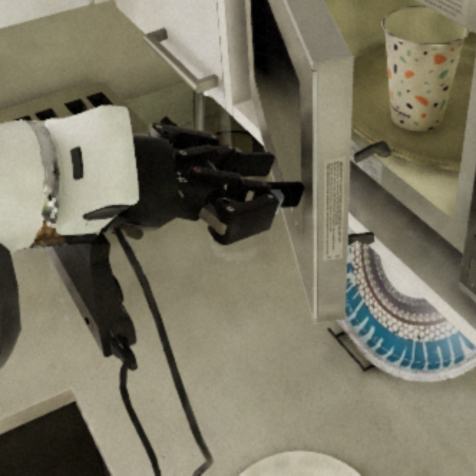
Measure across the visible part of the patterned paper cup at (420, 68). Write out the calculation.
True size ~ 7.1 cm
Endpoints: (387, 58), (452, 79)
Apparent size = sqrt((452 - 387)**2 + (79 - 58)**2) = 68 px
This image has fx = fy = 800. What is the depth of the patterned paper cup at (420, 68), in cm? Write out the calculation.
Distance = focal length * true size / apparent size = 800 * 7.1 / 68 = 83.5 cm
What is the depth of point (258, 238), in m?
1.61
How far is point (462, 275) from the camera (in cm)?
72.8
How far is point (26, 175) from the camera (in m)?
0.51
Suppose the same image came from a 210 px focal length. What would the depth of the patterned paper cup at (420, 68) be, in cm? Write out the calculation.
Distance = focal length * true size / apparent size = 210 * 7.1 / 68 = 21.9 cm
